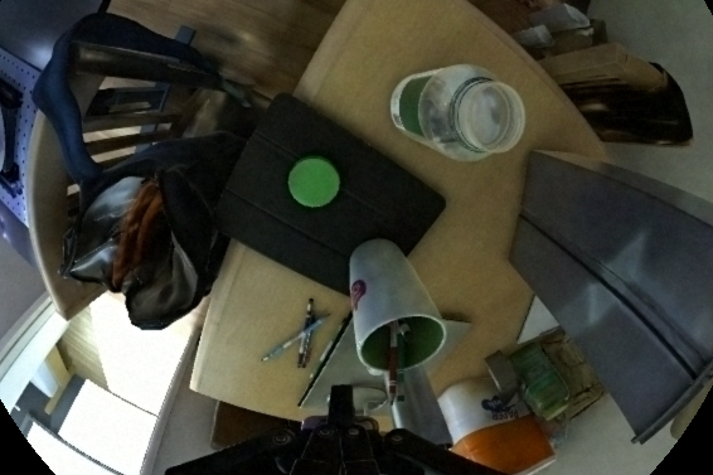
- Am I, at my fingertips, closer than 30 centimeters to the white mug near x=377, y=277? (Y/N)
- Y
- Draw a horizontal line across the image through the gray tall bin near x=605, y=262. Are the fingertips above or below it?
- The fingertips appear below the gray tall bin near x=605, y=262 in the image.
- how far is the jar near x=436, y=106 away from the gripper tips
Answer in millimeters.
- 197 millimeters in a straight line.
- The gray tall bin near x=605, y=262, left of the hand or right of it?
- Going by the photo, right.
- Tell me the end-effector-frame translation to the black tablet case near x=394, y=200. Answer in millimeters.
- It's 58 millimeters to the right, 121 millimeters up and 203 millimeters forward in the gripper's frame.
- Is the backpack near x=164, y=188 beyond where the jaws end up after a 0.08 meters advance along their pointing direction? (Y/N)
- Y
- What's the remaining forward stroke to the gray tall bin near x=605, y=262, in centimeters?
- 6.9 centimeters.
